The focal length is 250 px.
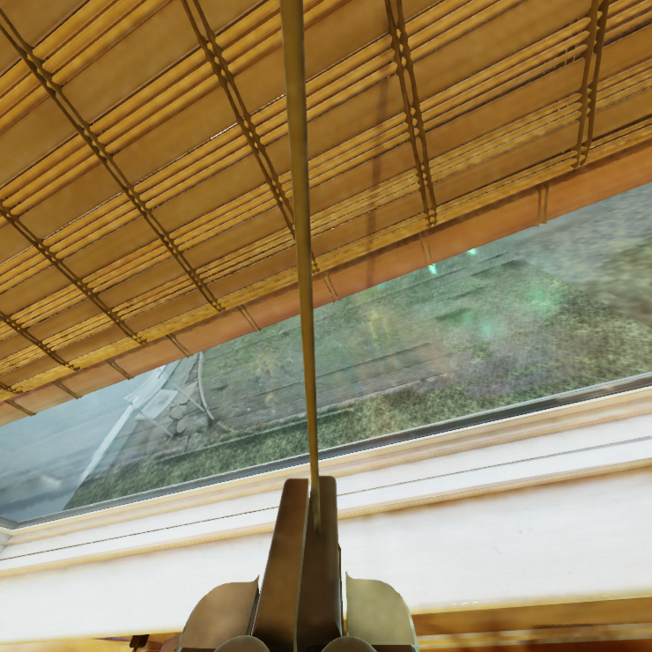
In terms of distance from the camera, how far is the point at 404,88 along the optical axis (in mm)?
75

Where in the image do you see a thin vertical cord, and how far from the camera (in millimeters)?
(301, 180), 20 millimeters

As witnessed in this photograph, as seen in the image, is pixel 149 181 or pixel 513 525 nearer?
pixel 149 181

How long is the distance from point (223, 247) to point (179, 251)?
19mm

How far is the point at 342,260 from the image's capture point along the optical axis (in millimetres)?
107

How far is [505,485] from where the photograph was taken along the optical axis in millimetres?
297

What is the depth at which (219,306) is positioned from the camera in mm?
119

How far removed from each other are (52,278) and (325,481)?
14.5 cm

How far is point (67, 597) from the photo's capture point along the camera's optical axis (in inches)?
16.59

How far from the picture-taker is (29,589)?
0.463 meters

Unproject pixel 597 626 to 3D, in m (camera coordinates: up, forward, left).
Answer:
(-0.842, 0.698, -0.763)

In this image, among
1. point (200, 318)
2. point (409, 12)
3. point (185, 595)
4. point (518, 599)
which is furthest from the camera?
point (185, 595)

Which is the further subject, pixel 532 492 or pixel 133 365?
pixel 532 492

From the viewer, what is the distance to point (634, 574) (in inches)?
8.88

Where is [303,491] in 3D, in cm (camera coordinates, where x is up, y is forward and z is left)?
(-4.7, 7.0, 0.6)

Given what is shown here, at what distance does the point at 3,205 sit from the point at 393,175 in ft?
0.486

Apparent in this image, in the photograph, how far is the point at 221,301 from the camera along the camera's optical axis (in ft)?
0.385

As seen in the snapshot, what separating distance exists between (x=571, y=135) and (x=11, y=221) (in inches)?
8.16
